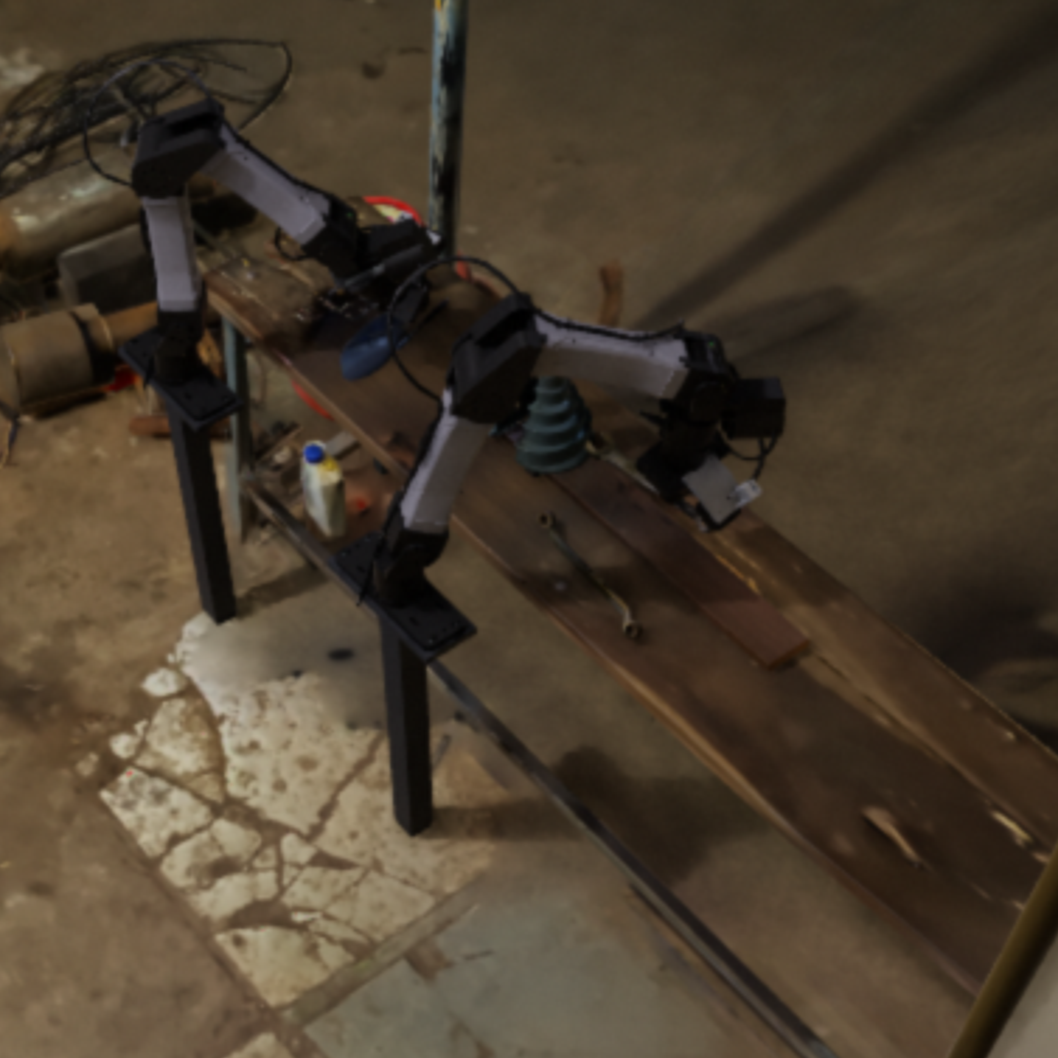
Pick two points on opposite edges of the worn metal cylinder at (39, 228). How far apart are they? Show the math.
True size ≈ 16.0 cm
Endpoints: (22, 187), (57, 269)
Size in pixels = √((57 − 22)² + (269 − 187)²) = 89 px
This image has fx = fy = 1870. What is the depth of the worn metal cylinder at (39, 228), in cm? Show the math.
Depth = focal length × true size / size in pixels = 1870 × 16.0 / 89 = 336.2 cm
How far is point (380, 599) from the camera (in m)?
2.361
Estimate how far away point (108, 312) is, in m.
3.407
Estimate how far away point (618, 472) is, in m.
2.482
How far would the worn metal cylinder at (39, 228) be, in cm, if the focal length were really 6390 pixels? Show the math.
Depth = focal length × true size / size in pixels = 6390 × 16.0 / 89 = 1148.8 cm
